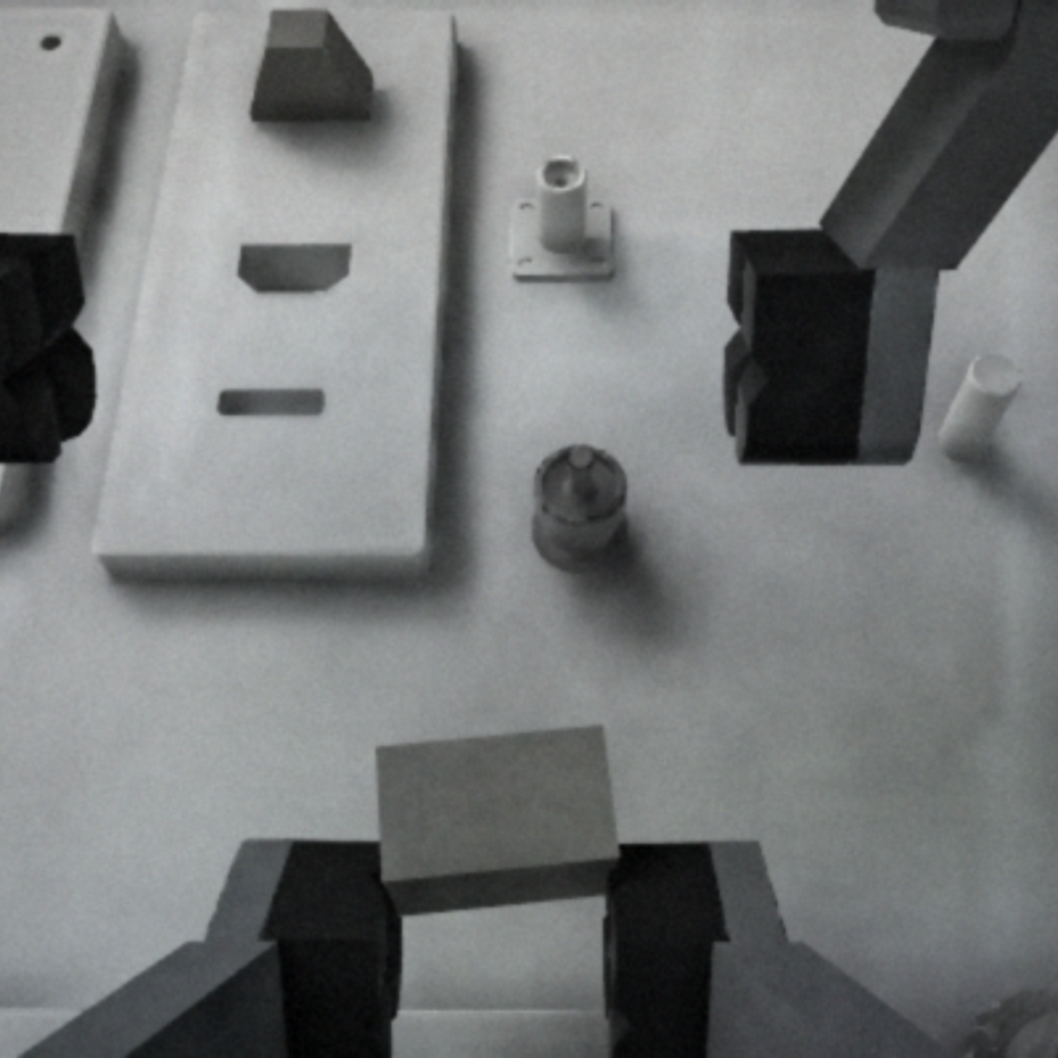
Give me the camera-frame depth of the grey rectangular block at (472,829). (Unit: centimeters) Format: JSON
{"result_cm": 11.4}
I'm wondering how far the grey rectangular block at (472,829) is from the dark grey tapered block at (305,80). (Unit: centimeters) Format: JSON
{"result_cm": 15.3}
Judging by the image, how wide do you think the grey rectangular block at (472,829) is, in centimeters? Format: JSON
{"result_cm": 2.1}
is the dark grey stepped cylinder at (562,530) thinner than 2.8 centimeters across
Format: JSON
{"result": true}
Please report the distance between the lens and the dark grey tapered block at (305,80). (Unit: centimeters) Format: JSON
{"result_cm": 22.2}
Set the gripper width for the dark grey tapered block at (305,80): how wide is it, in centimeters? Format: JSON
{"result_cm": 2.0}
